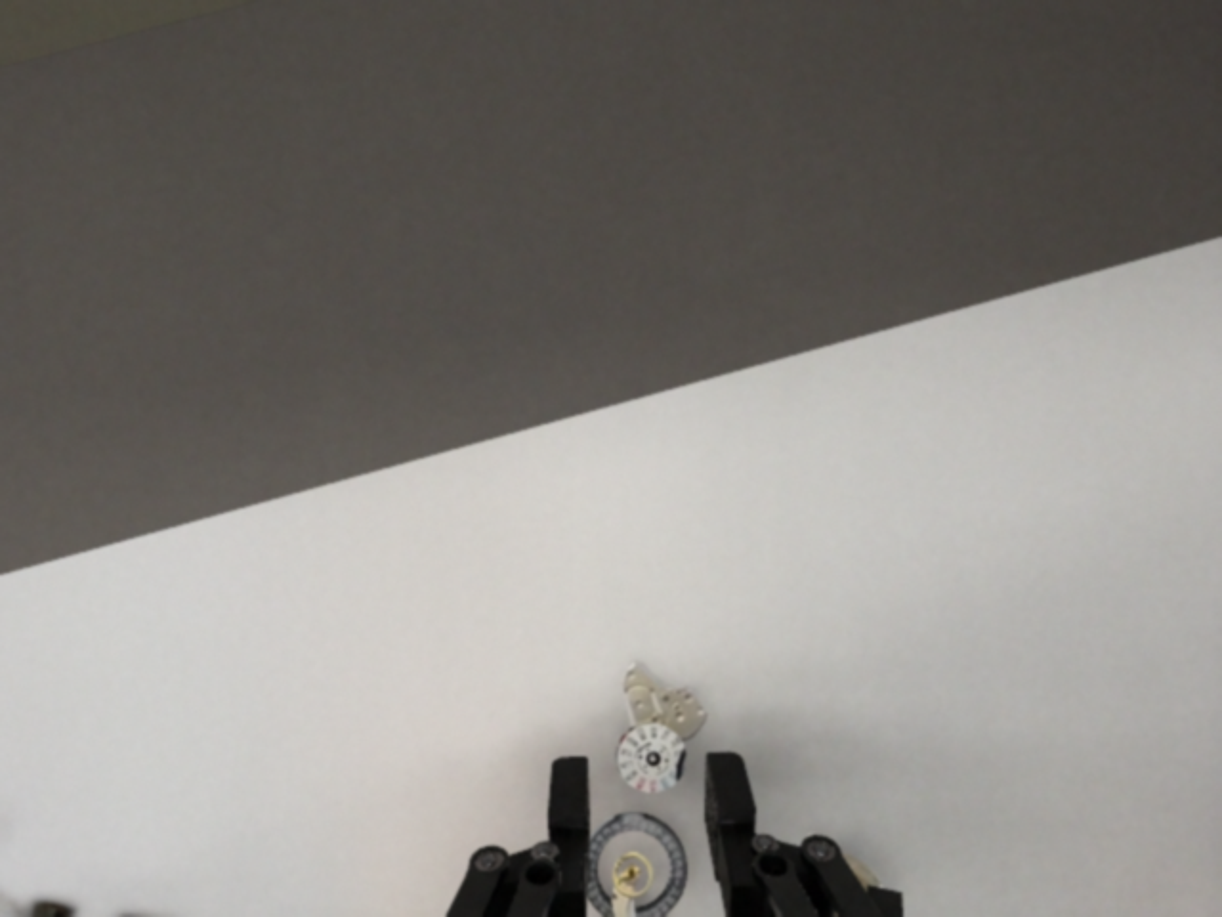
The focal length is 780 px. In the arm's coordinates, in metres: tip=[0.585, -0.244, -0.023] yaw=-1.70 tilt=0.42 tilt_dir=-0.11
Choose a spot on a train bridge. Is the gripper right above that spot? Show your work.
Train bridge: pixel (682, 711)
Spot straight below the gripper: (644, 772)
Gap right in the image ≈ 0.009 m
Gap up in the image ≈ 0.014 m
Image right, in the arm's axes = (cos(yaw), sin(yaw)) = (cos(-1.70), sin(-1.70)) = (-0.129, -0.992)
Image up, in the arm's axes = (-sin(yaw), cos(yaw)) = (0.992, -0.129)
Move = gap right × image right + gap up × image up = 0.009 × (-0.129, -0.992) + 0.014 × (0.992, -0.129) = (0.013, -0.011) m
Goal = tip + move = (0.585, -0.244) + (0.013, -0.011) = (0.598, -0.255) m
Length of the move = √(0.013² + (-0.011)²) = 0.017 m
Lined up (within 0.02 m)? 0.017 < 0.02, so yes
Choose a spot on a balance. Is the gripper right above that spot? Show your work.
Balance: pixel (625, 881)
Spot straight below the gripper: (644, 772)
Gap right in the image ≈ -0.006 m
Gap up in the image ≈ -0.024 m
Image right, in the arm's axes = (cos(yaw), sin(yaw)) = (cos(-1.70), sin(-1.70)) = (-0.129, -0.992)
Image up, in the arm's axes = (-sin(yaw), cos(yaw)) = (0.992, -0.129)
Move = gap right × image right + gap up × image up = -0.006 × (-0.129, -0.992) + (-0.024) × (0.992, -0.129) = (-0.023, 0.009) m
Goal = tip + move = (0.585, -0.244) + (-0.023, 0.009) = (0.562, -0.235) m
Length of the move = √((-0.023)² + 0.009²) = 0.025 m
Lined up (within 0.02 m)? 0.025 ≥ 0.02, so no
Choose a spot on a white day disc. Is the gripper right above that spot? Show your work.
White day disc: pixel (642, 746)
Spot straight below the gripper: (644, 772)
Gap right in the image ≈ -0.001 m
Gap up in the image ≈ 0.007 m
Image right, in the arm's axes = (cos(yaw), sin(yaw)) = (cos(-1.70), sin(-1.70)) = (-0.129, -0.992)
Image up, in the arm's axes = (-sin(yaw), cos(yaw)) = (0.992, -0.129)
Move = gap right × image right + gap up × image up = -0.001 × (-0.129, -0.992) + 0.007 × (0.992, -0.129) = (0.007, 0.000) m
Goal = tip + move = (0.585, -0.244) + (0.007, 0.000) = (0.592, -0.244) m
Length of the move = √(0.007² + 0.000²) = 0.007 m
Lined up (within 0.02 m)? 0.007 < 0.02, so yes
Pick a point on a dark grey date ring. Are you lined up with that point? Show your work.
Dark grey date ring: pixel (678, 864)
Spot straight below the gripper: (644, 772)
Gap right in the image ≈ 0.008 m
Gap up in the image ≈ -0.021 m
Image right, in the arm's axes = (cos(yaw), sin(yaw)) = (cos(-1.70), sin(-1.70)) = (-0.129, -0.992)
Image up, in the arm's axes = (-sin(yaw), cos(yaw)) = (0.992, -0.129)
Move = gap right × image right + gap up × image up = 0.008 × (-0.129, -0.992) + (-0.021) × (0.992, -0.129) = (-0.022, -0.005) m
Goal = tip + move = (0.585, -0.244) + (-0.022, -0.005) = (0.563, -0.249) m
Length of the move = √((-0.022)² + (-0.005)²) = 0.023 m
Lined up (within 0.02 m)? 0.023 ≥ 0.02, so no
